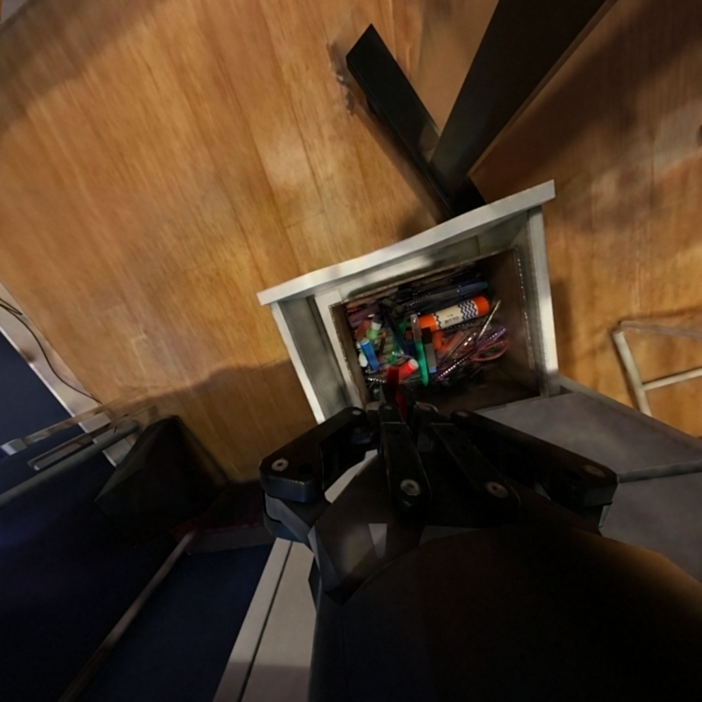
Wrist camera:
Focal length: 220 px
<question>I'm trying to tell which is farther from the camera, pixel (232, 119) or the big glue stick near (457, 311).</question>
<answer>pixel (232, 119)</answer>
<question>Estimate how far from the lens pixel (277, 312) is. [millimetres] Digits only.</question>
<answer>280</answer>
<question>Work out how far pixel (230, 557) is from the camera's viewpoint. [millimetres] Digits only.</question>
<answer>995</answer>
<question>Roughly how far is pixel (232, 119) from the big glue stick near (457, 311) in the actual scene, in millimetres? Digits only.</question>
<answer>837</answer>
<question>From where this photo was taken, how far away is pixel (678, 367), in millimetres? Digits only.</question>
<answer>661</answer>
